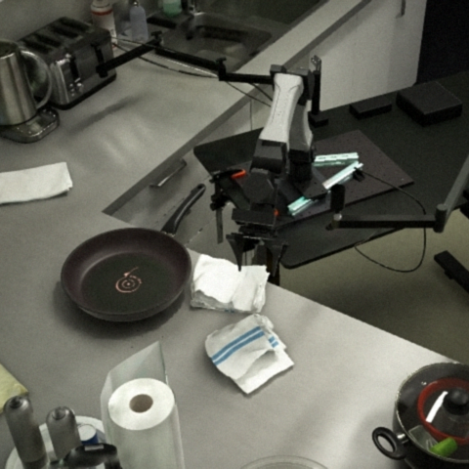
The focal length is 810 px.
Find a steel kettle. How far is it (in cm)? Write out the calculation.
Position in the image: (10, 106)
Endpoints: (0, 39), (25, 121)
Apparent span = sqrt((25 - 0)^2 + (121 - 39)^2) = 86 px
Real span ≈ 25.0 cm
Depth = focal length * real span / apparent span = 810 * 25.0 / 86 = 235.5 cm
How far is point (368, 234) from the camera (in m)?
2.154
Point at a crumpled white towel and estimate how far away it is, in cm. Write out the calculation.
Position in the image: (262, 351)
Endpoints: (230, 324), (266, 380)
Apparent span = sqrt((266 - 230)^2 + (380 - 324)^2) = 67 px
Real span ≈ 15.3 cm
Depth = focal length * real span / apparent span = 810 * 15.3 / 67 = 185.0 cm
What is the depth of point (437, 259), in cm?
343.3
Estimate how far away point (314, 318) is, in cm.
196.5
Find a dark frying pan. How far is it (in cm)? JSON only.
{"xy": [123, 267], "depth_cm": 205.6}
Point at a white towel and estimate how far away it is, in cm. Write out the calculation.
Position in the image: (238, 286)
Endpoints: (191, 279), (264, 291)
Apparent span = sqrt((264 - 191)^2 + (291 - 279)^2) = 74 px
Real span ≈ 18.4 cm
Depth = focal length * real span / apparent span = 810 * 18.4 / 74 = 201.4 cm
